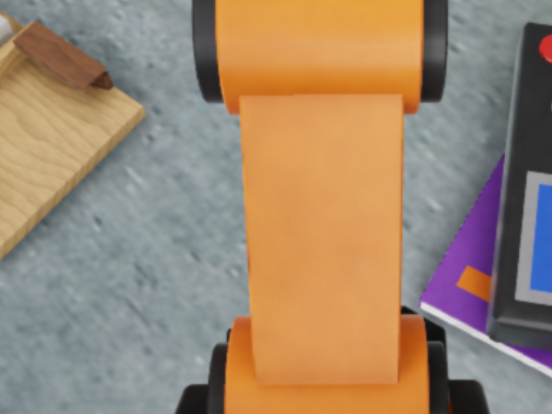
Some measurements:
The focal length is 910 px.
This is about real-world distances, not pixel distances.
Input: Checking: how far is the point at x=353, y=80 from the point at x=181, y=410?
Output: approximately 6.6cm
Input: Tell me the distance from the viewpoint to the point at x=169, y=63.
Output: approximately 34.2cm
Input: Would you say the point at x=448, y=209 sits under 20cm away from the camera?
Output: nope
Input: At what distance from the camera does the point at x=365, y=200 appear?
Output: approximately 11.4cm
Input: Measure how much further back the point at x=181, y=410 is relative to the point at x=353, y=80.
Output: approximately 3.9cm
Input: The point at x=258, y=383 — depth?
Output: approximately 12.6cm
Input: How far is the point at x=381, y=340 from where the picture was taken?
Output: approximately 12.2cm
